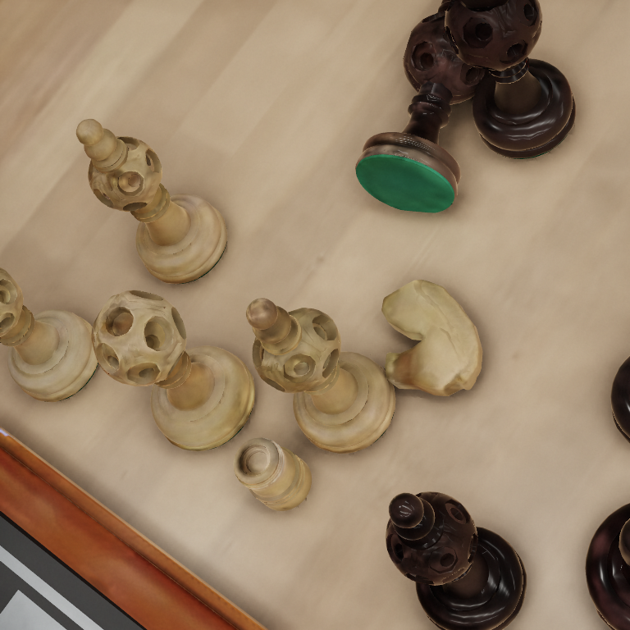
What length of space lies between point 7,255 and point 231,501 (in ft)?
0.417

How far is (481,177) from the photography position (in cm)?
39.8

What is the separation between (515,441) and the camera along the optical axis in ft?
1.178

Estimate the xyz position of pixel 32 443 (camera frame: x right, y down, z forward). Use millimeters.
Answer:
(-87, 39, 413)

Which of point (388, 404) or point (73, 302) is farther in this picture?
point (73, 302)

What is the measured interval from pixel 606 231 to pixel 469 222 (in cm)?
4.0

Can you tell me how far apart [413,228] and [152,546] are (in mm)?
120

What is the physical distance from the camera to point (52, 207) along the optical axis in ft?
1.479

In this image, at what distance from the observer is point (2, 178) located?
464 millimetres

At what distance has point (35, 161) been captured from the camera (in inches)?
18.20

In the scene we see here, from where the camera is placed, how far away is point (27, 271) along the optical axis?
1.452 feet

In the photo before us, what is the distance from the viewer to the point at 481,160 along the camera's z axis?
0.400 meters

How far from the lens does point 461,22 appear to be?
13.91 inches

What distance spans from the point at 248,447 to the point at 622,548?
0.350ft

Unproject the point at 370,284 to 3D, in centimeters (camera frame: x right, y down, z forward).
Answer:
(1.6, -0.9, 39.5)

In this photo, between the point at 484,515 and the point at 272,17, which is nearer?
the point at 484,515

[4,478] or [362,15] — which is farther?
[362,15]
